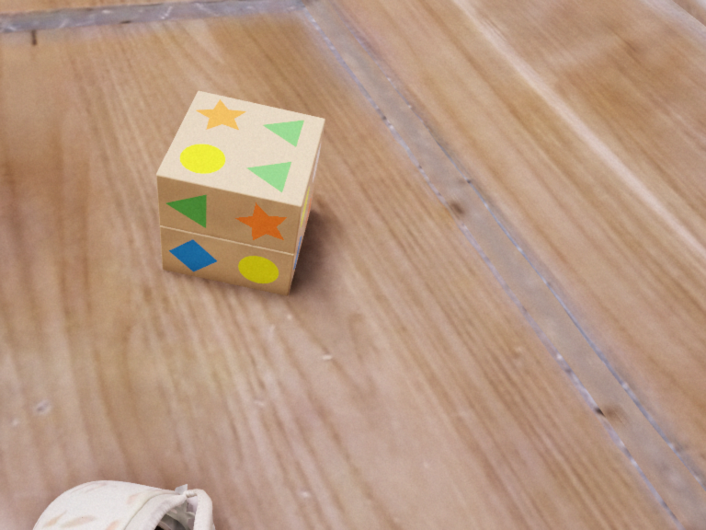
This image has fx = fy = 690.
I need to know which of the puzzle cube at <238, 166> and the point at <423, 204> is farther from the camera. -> the point at <423, 204>
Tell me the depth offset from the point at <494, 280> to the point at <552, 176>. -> 0.053 metres
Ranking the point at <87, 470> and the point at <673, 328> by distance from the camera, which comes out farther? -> the point at <673, 328>
